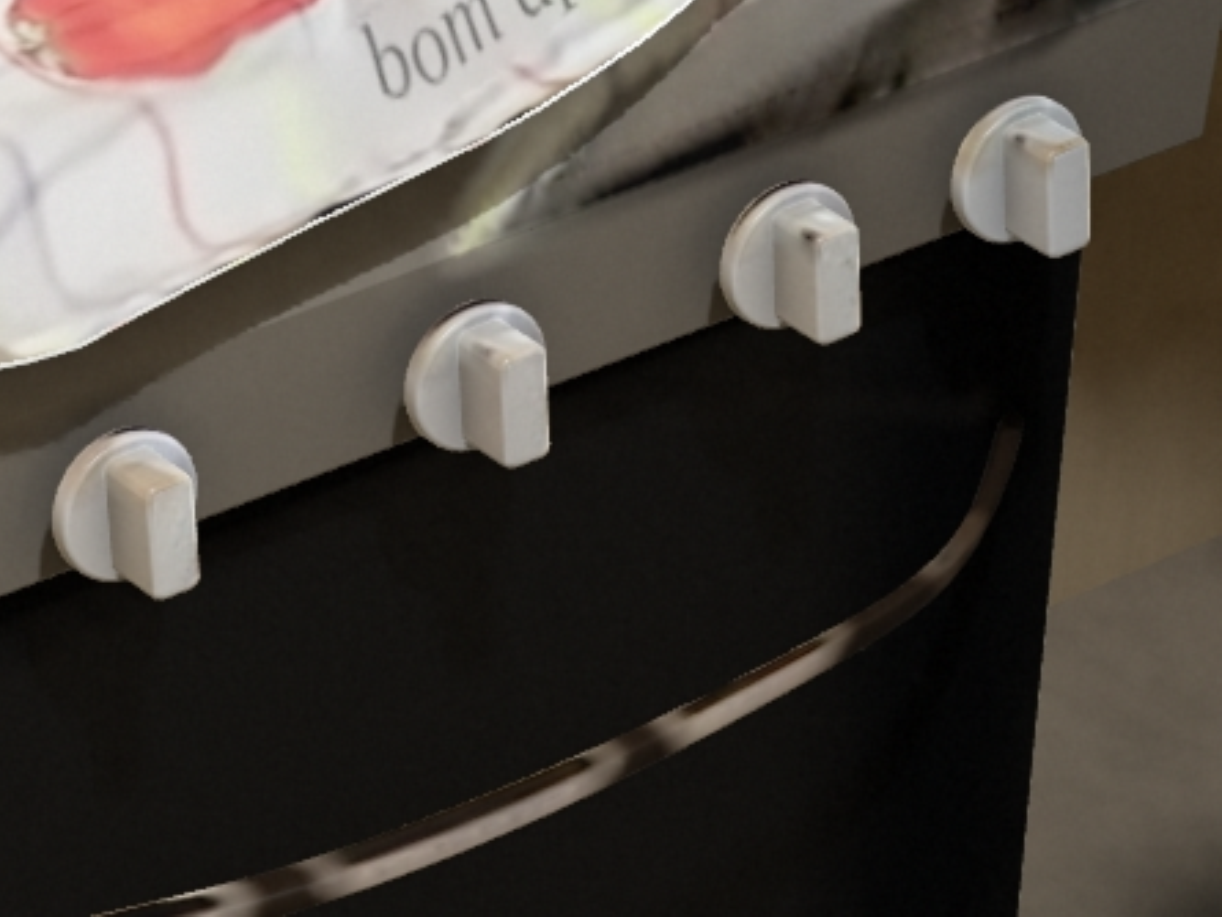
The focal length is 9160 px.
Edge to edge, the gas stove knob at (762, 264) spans 0.1 ft.
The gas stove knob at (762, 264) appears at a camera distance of 7.1 ft.
